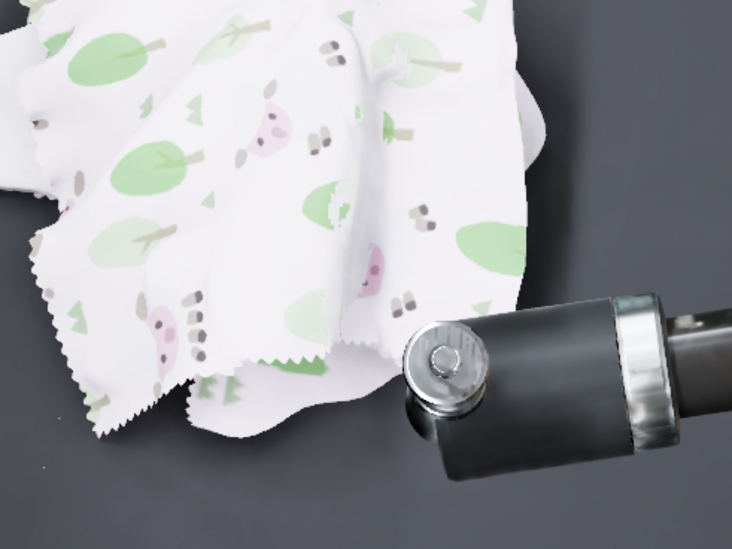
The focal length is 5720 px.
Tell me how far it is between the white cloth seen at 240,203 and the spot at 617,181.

0.10 meters

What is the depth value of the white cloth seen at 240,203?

1.31 meters

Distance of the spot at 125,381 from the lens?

1.33 meters

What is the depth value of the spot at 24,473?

1.34 meters

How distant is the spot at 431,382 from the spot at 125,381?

0.26 meters

